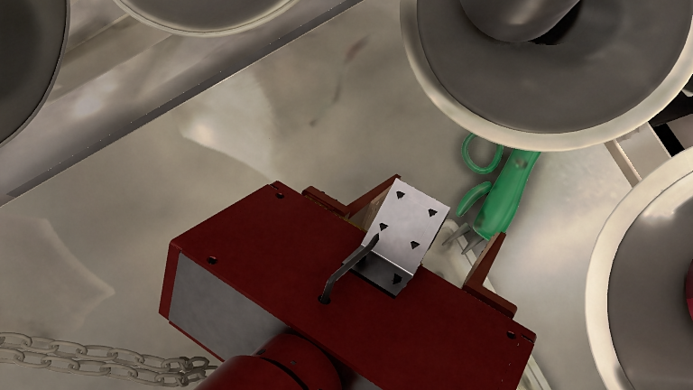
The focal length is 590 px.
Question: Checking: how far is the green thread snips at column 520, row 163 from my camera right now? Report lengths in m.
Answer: Looking through the camera, the green thread snips at column 520, row 163 is about 0.39 meters away.

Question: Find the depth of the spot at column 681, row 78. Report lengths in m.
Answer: In camera coordinates, the spot at column 681, row 78 has a depth of 0.23 meters.

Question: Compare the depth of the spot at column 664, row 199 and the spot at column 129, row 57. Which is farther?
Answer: Of the spot at column 664, row 199 and the spot at column 129, row 57, the one sitting further away is the spot at column 129, row 57.

